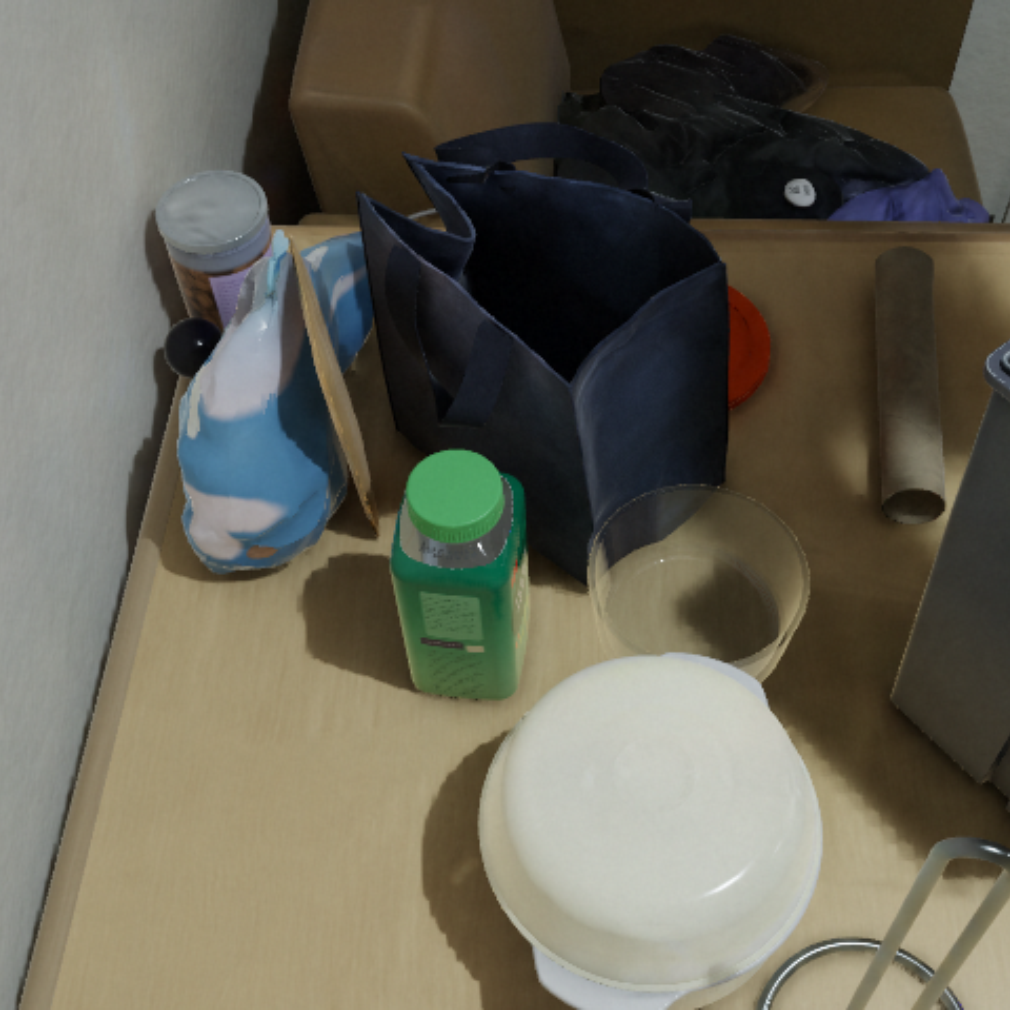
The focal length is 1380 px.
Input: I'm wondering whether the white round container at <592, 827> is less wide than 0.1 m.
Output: No
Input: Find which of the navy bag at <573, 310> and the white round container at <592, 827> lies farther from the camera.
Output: The navy bag
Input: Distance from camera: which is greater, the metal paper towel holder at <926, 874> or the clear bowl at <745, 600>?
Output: The clear bowl
